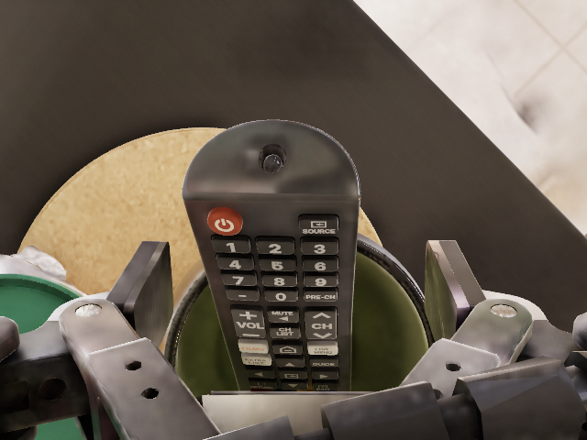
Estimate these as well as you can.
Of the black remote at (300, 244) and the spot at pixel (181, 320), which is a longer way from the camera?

The spot at pixel (181, 320), it's more distant.

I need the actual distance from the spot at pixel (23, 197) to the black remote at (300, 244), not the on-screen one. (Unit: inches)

8.0 inches or so.

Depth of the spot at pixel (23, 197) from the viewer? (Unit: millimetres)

Roughly 338 millimetres from the viewpoint.

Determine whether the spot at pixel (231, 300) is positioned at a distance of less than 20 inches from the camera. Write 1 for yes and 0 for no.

1

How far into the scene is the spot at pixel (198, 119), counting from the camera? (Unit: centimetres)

34.9 centimetres from the camera.

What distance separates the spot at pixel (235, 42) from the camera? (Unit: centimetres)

That's 35.5 centimetres.

